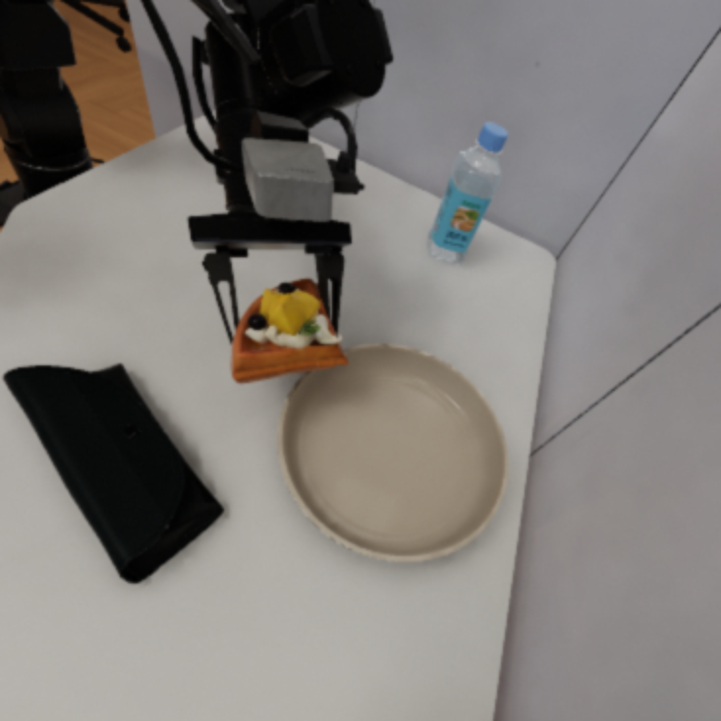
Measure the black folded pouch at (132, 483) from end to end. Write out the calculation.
Real span ~ 16.5 cm
Endpoints: (54, 365), (178, 552)
Span in pixels = sqrt((178 - 54)**2 + (552 - 365)**2) = 224 px
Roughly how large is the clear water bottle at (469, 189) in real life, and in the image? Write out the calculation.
Real span ~ 14.7 cm
Endpoints: (435, 259), (488, 151)
Span in pixels = sqrt((488 - 435)**2 + (259 - 151)**2) = 120 px
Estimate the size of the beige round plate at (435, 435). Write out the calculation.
Real span ~ 20.7 cm
Endpoints: (277, 452), (506, 452)
Span in pixels = 506 - 277 = 229 px
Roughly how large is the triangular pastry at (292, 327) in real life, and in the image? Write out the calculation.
Real span ~ 7.1 cm
Endpoints: (233, 338), (330, 321)
Span in pixels = sqrt((330 - 233)**2 + (338 - 321)**2) = 98 px
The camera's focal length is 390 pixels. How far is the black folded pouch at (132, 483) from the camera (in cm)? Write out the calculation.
Depth = focal length * real span / span in pixels = 390 * 16.5 / 224 = 28.7 cm
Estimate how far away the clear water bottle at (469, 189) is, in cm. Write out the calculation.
Depth = focal length * real span / span in pixels = 390 * 14.7 / 120 = 47.8 cm
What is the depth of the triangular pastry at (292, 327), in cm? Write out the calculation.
Depth = focal length * real span / span in pixels = 390 * 7.1 / 98 = 28.3 cm
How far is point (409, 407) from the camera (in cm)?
40.5
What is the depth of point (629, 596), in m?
0.227
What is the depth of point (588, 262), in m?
0.525
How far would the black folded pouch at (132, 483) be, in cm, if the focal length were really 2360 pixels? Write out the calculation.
Depth = focal length * real span / span in pixels = 2360 * 16.5 / 224 = 173.8 cm
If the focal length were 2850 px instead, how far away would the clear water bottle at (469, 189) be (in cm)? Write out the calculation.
Depth = focal length * real span / span in pixels = 2850 * 14.7 / 120 = 349.1 cm
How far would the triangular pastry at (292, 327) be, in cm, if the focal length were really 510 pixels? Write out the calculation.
Depth = focal length * real span / span in pixels = 510 * 7.1 / 98 = 36.9 cm
